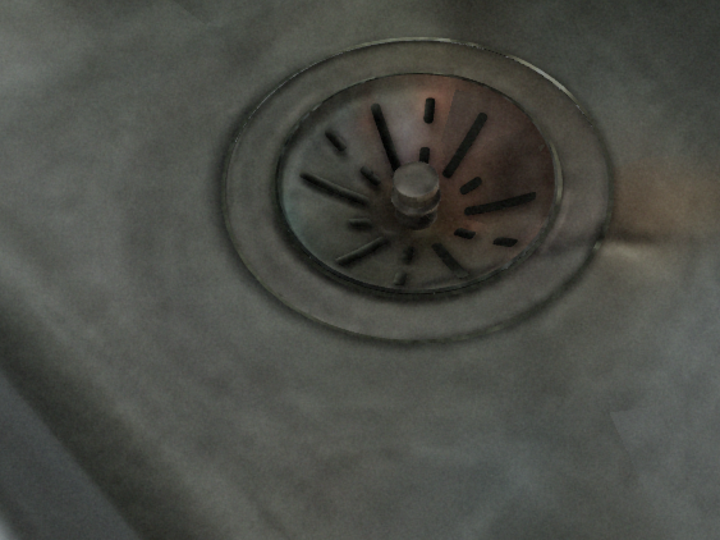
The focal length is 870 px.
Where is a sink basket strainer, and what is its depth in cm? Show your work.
Location: (383, 164)
Opposite edges: (274, 183), (557, 183)
Size in the image = 557 - 274 = 283 px
Actual size ≈ 8.6 cm
Distance = focal length × actual size / size in the image = 870 × 8.6 / 283 = 26.4 cm
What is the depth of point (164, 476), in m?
0.19
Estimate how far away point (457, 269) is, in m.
0.25
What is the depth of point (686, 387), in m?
0.21
